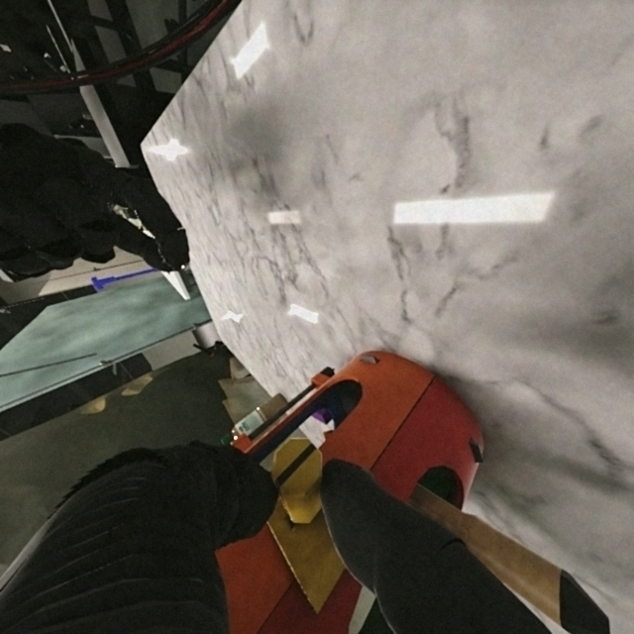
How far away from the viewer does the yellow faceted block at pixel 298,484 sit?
About 2.4in.
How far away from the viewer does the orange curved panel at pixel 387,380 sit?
About 6.5in.
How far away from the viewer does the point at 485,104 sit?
About 3.6in.
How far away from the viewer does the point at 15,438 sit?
About 26.8in.
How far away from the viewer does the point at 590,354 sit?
About 3.9in.
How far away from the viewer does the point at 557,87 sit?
About 3.0in.
